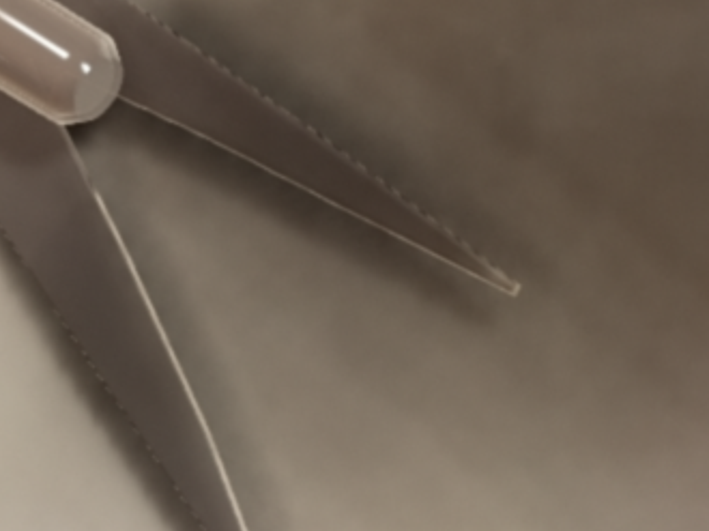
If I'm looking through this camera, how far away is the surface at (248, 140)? 0.288 m
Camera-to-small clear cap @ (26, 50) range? 0.288 m
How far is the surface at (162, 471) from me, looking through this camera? 0.290 m
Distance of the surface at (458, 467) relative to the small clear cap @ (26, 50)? 0.064 m
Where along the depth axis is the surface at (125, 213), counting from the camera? 0.299 m
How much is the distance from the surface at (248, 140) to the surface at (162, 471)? 0.037 m
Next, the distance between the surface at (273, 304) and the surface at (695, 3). 0.055 m
